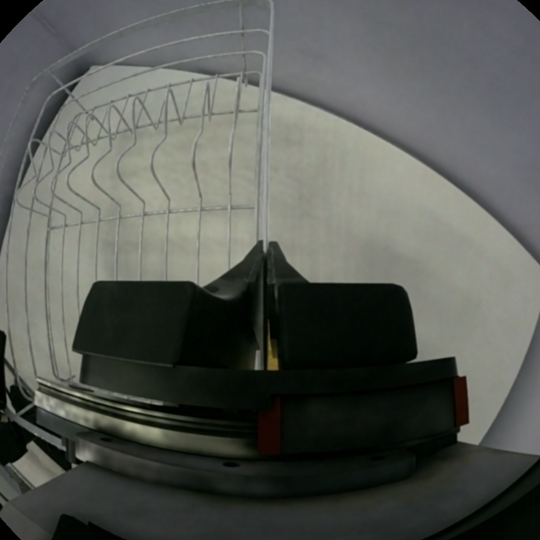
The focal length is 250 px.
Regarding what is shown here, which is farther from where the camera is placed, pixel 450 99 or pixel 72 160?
pixel 72 160

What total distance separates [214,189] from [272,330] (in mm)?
292

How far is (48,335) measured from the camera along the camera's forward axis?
230 mm

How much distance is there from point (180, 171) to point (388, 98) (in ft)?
0.993

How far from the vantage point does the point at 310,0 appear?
15.5 cm

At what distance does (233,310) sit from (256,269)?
36 mm

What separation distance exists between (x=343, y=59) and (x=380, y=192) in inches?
7.42

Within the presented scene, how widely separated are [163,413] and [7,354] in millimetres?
693

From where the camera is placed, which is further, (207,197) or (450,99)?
(207,197)

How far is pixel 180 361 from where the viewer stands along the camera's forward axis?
3.0cm

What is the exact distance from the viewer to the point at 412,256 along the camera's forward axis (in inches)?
12.41

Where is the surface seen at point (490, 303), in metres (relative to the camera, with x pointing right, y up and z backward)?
(0.370, -0.052, -0.307)

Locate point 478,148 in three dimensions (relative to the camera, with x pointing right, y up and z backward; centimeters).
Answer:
(27.3, 16.5, -22.7)

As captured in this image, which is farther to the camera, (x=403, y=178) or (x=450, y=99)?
(x=403, y=178)

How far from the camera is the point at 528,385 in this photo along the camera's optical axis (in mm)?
283

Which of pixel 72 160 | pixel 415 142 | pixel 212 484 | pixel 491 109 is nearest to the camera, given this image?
pixel 212 484

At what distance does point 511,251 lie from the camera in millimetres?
308

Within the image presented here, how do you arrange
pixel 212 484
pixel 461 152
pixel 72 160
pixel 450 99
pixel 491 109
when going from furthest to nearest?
pixel 72 160 → pixel 461 152 → pixel 450 99 → pixel 491 109 → pixel 212 484

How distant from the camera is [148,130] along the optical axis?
335 mm

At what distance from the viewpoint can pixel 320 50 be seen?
227 millimetres

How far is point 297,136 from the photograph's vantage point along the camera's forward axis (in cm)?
32.6

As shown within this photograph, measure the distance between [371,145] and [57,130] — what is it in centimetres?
61.5

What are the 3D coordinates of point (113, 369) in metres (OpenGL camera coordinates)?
(-0.022, -0.014, -0.029)
